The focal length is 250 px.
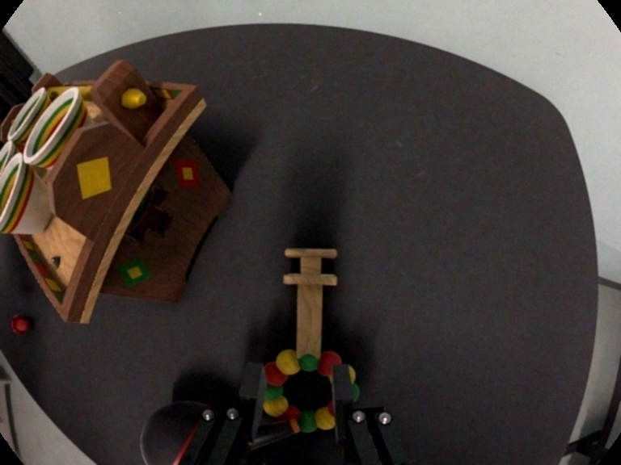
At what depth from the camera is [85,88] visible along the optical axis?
7.8 centimetres

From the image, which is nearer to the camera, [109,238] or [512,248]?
[109,238]

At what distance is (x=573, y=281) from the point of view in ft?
0.510

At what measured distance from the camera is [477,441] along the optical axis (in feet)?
0.407

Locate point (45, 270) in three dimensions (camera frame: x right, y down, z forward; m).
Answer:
(-0.124, 0.018, 0.072)

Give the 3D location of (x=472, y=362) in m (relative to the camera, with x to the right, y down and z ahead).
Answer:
(0.122, 0.097, 0.147)

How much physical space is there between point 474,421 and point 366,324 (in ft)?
0.420

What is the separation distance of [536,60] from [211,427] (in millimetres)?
505

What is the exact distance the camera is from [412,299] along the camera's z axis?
16.4 centimetres

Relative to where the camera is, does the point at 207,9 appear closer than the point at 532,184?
No

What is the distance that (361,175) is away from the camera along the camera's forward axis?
7.65 inches

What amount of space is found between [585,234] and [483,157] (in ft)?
0.558

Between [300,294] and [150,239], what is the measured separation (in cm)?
9.0

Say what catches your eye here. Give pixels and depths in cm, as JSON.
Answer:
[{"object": "beaded ring", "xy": [293, 363], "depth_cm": 13.5}, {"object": "tray", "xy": [81, 226], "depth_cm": 6.0}, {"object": "long yellow rod", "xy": [139, 98], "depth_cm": 7.1}]

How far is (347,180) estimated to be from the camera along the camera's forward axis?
0.635 feet

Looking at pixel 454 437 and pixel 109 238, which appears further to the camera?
pixel 454 437

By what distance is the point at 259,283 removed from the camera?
173 millimetres

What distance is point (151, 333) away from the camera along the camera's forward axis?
163 mm
